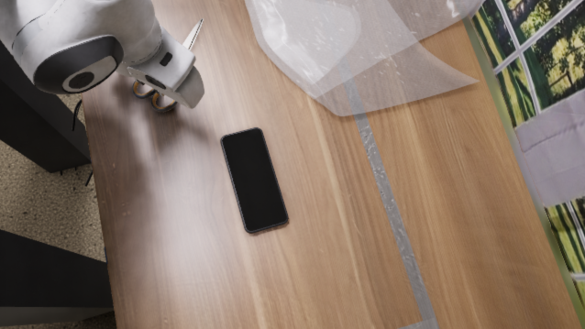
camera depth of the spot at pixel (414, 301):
80.8 cm
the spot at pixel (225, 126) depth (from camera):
86.8 cm
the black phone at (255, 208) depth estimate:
82.2 cm
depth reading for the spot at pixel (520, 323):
81.1 cm
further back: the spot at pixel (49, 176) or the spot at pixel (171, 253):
the spot at pixel (49, 176)
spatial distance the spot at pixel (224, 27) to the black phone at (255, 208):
35.1 cm
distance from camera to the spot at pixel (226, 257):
80.5 cm
